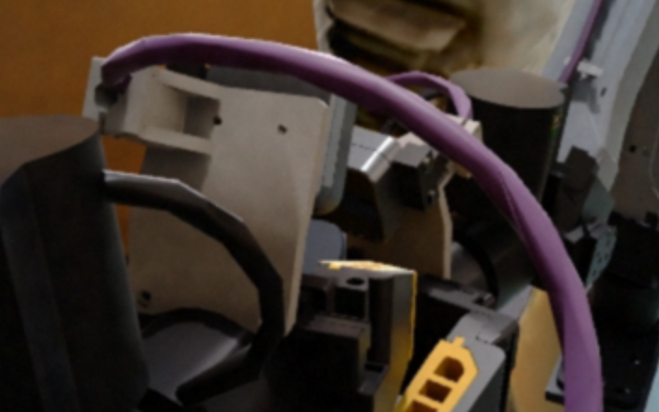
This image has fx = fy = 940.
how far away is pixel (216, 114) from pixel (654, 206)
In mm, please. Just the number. 510
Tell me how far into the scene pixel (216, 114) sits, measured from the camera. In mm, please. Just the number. 270
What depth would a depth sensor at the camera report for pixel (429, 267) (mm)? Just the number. 412
